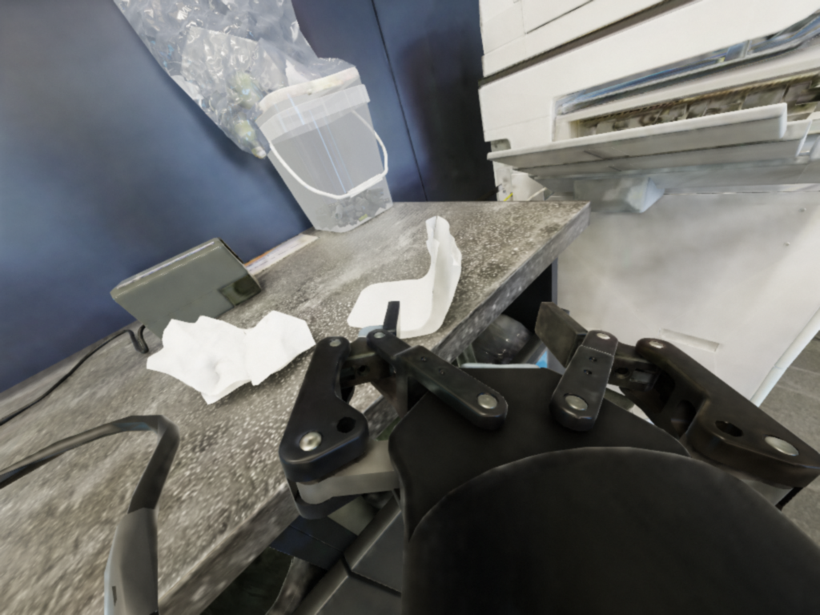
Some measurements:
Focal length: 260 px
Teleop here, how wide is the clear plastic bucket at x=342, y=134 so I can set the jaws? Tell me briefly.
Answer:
I'd put it at 23.9 cm.
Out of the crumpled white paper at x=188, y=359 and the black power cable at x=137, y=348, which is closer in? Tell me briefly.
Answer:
The crumpled white paper is closer.
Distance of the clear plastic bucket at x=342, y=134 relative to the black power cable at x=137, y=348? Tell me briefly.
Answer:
I'd say 50.0 cm.
